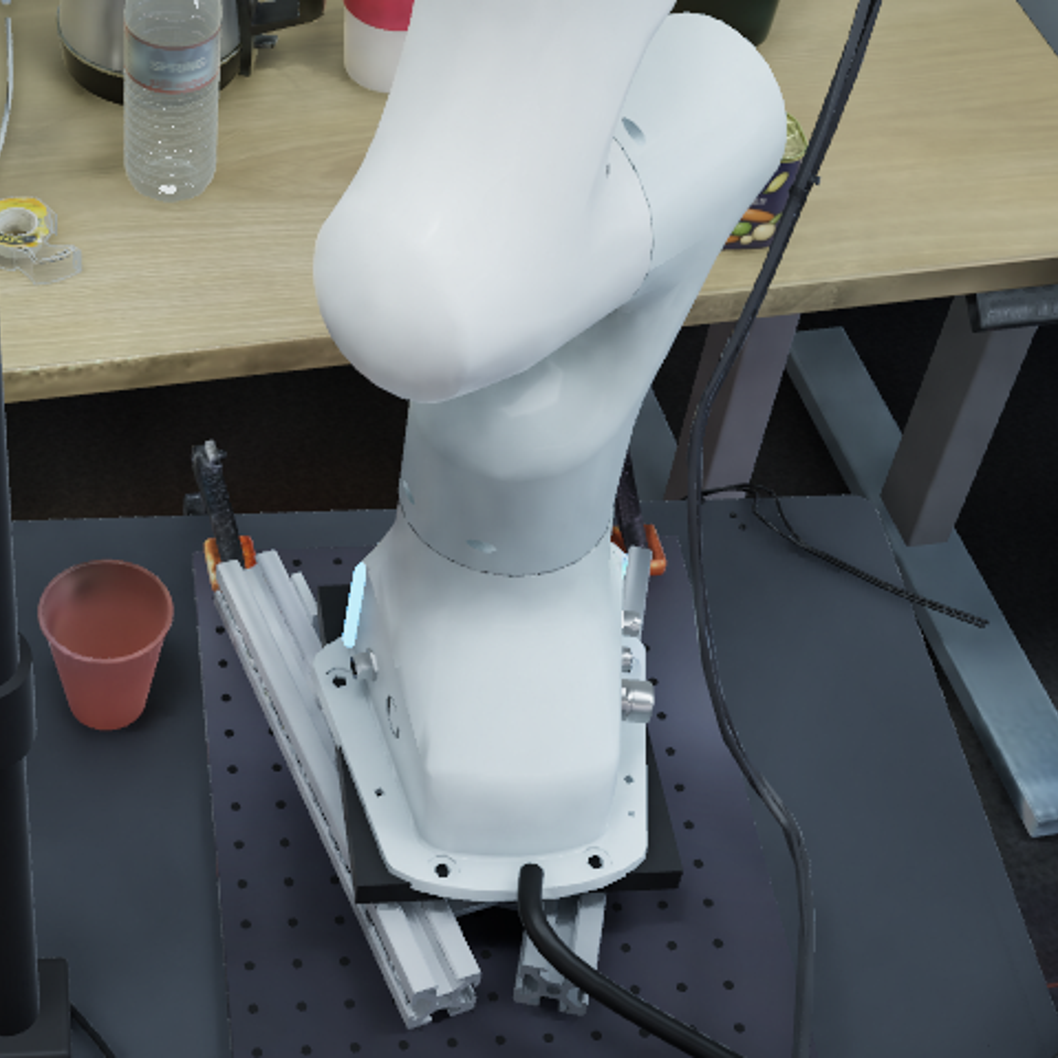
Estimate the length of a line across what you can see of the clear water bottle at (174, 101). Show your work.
True span: about 6.4 cm
Endpoints: (123, 101), (218, 101)
Apparent span = 218 - 123 = 95 px
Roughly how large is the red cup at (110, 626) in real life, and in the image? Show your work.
True span: about 9.4 cm
Endpoints: (87, 562), (142, 711)
Apparent span = sqrt((142 - 87)^2 + (711 - 562)^2) = 159 px
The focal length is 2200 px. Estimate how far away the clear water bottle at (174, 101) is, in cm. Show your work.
Distance from the camera = focal length * true span / apparent span = 2200 * 6.4 / 95 = 148.2 cm
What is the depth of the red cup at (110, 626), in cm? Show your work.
Distance from the camera = focal length * true span / apparent span = 2200 * 9.4 / 159 = 130.1 cm
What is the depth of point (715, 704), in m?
1.124
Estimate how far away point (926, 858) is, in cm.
124.5
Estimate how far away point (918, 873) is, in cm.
123.7
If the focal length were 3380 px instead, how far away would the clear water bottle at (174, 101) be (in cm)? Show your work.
Distance from the camera = focal length * true span / apparent span = 3380 * 6.4 / 95 = 227.7 cm
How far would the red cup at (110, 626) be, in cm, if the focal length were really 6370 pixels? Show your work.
Distance from the camera = focal length * true span / apparent span = 6370 * 9.4 / 159 = 376.6 cm
